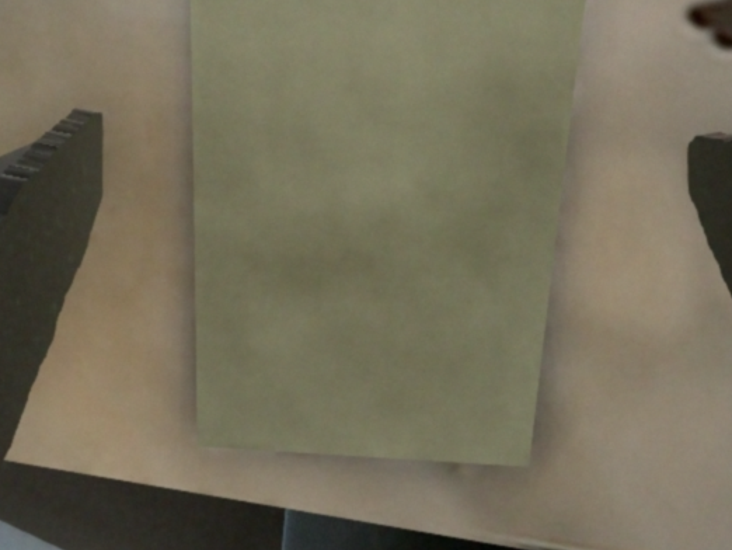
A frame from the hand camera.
In the actual world, the spot at 307,432 is how far from the rectangular card at 422,316? Answer in a sentence.
Answer: Measured in 3D, the distance from the spot at 307,432 to the rectangular card at 422,316 is 33 millimetres.
Say the depth of the rectangular card at 422,316. Answer in a sentence.
Answer: From where the picture was taken, the rectangular card at 422,316 is about 174 millimetres away.
Could you estimate how far the spot at 247,282 is from the camera? Answer in a sentence.
Answer: The estimated depth of the spot at 247,282 from the camera is 172 millimetres.
